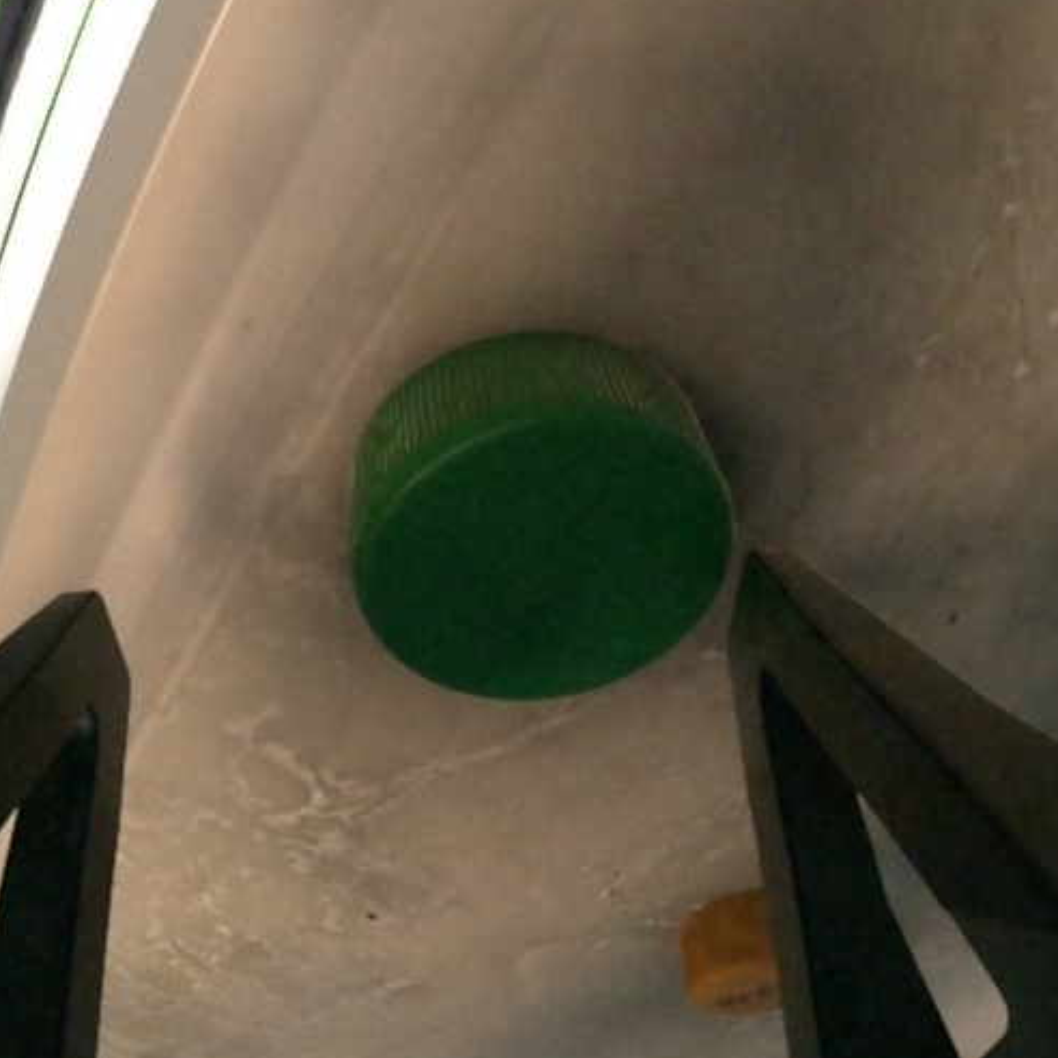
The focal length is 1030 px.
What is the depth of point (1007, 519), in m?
0.117
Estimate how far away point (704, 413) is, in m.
0.108
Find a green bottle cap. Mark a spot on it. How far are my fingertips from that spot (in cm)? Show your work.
Where the fingertips would meet: at (418, 622), depth ≈ 10.1 cm
Green bottle cap: at (495, 506), depth ≈ 9.5 cm
Ahead = object depth - fingertip depth = 9.5 - 10.1 = -0.6 cm
Right of the fingertips ≈ 0.7 cm
Down from the fingertips ≈ -1.2 cm
Distance = √(ahead² + right² + down²) = √((-0.6)² + 0.7² + (-1.2)²) = 1.5 cm
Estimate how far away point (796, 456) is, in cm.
11.1
